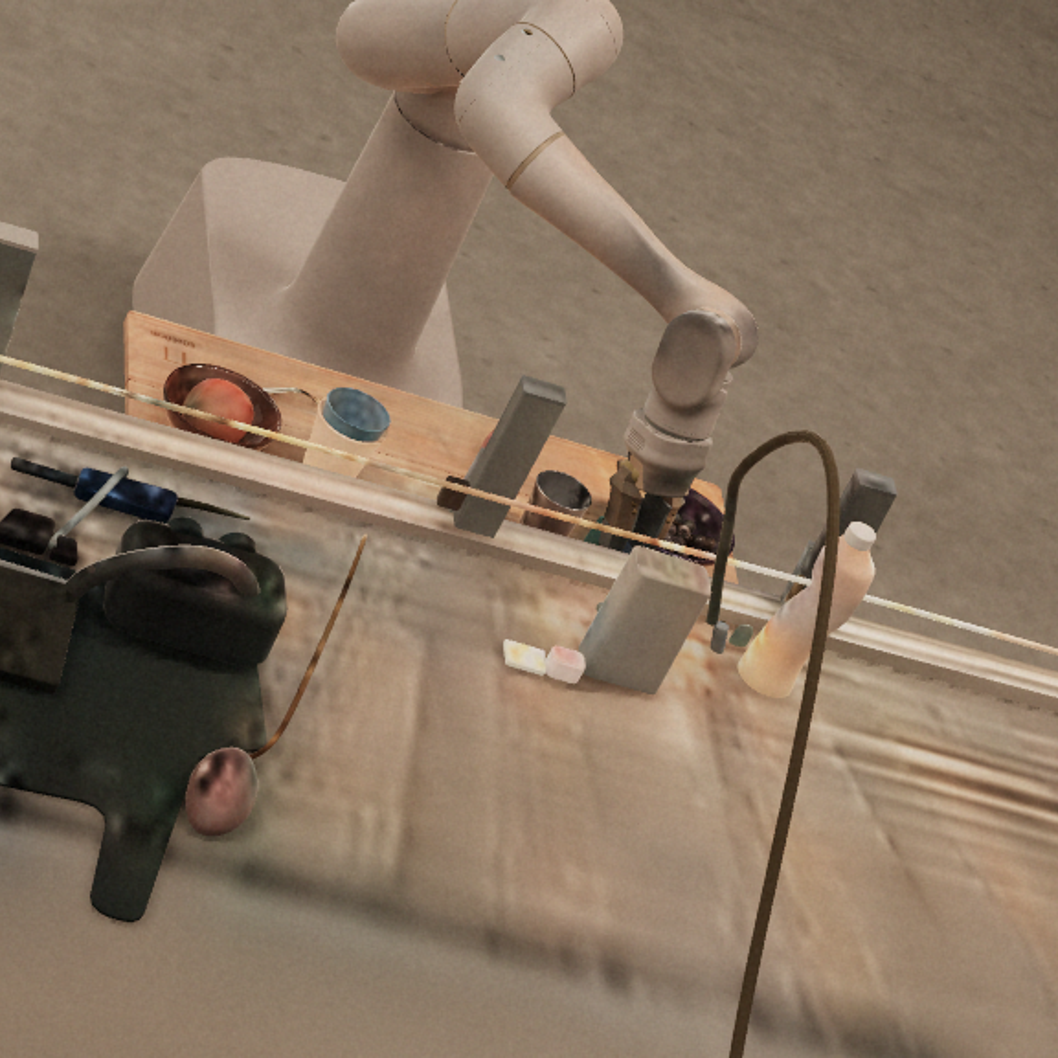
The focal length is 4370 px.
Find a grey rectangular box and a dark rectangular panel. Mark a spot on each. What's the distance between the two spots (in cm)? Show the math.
Grey rectangular box: at (638, 614), depth ≈ 447.8 cm
Dark rectangular panel: at (0, 616), depth ≈ 416.7 cm
Gap across the image ≈ 60.6 cm
Depth gap = 447.8 - 416.7 = 31.1 cm
Straight-line distance = √(gap across the image² + depth gap²) = √(60.6² + 31.1²) = 68.1 cm
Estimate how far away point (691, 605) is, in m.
4.48
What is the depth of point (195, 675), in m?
4.25
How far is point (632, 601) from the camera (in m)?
4.47
